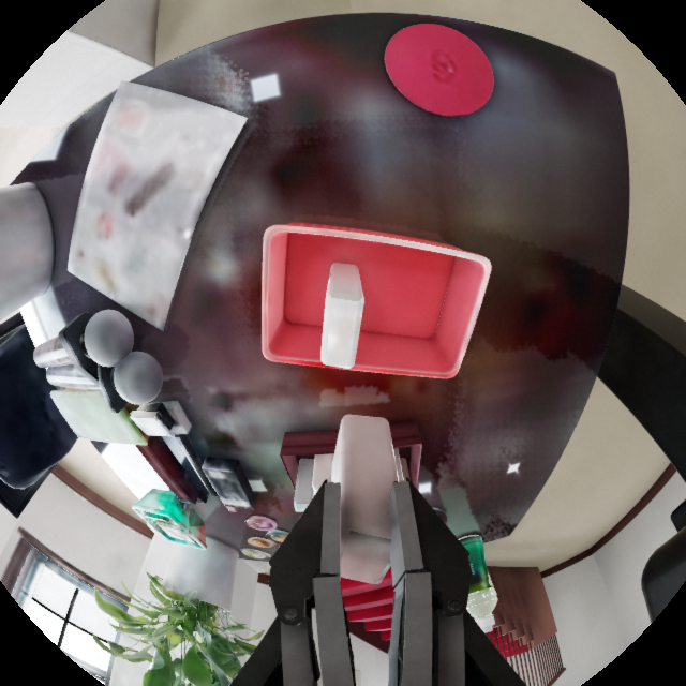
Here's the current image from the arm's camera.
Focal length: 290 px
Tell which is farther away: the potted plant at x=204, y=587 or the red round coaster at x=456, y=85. The potted plant
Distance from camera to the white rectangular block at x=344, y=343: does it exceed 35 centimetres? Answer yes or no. No
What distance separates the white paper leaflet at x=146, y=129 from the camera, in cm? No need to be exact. 15 centimetres
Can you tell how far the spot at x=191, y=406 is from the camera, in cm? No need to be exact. 30 centimetres
